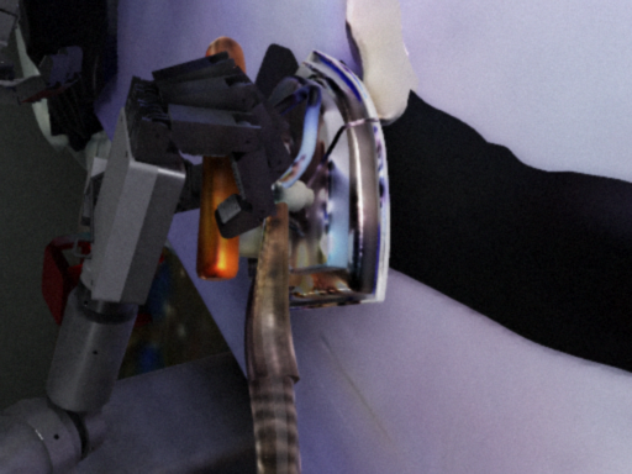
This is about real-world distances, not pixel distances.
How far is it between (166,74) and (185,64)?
18 millimetres

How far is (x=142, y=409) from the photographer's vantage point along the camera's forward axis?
25.82 inches

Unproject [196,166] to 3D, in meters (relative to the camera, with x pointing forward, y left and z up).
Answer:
(0.462, 0.097, 0.058)

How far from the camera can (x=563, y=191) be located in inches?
14.11

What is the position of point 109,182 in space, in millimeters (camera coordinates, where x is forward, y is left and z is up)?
(386, 140, 37)

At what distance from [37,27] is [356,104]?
670 millimetres

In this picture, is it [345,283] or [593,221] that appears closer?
[593,221]

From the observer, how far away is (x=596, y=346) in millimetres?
352

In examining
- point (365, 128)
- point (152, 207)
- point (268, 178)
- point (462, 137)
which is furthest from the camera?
point (365, 128)

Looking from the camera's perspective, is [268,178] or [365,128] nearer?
[268,178]

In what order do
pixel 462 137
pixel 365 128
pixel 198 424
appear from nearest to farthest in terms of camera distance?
pixel 462 137, pixel 365 128, pixel 198 424

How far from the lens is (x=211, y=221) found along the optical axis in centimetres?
40.7

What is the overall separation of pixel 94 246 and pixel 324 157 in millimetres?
177

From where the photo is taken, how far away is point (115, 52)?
0.859 metres

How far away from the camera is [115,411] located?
64.0 centimetres

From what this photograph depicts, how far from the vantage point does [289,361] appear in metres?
0.373

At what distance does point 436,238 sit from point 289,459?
19.6cm

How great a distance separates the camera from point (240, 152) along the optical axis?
35.6 cm

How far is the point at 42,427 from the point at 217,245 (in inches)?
7.50

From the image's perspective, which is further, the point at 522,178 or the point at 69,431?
the point at 69,431

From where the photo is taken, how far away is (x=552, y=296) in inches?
14.58

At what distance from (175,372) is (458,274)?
0.427m

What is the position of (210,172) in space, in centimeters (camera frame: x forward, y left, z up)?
(41.7, 7.7, 4.8)
